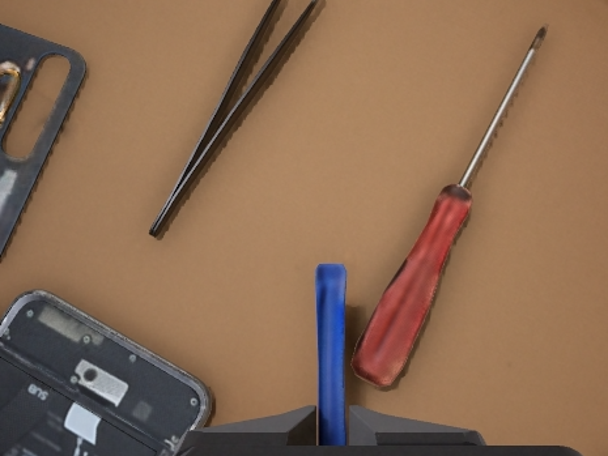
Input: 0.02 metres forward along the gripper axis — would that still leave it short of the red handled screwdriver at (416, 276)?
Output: yes
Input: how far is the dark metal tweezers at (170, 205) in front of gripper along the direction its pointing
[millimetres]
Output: 66 millimetres from the fingertips.
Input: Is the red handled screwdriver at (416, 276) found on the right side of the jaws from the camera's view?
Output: yes
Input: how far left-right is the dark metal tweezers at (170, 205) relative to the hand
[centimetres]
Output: My estimate is 5.5 centimetres to the left.
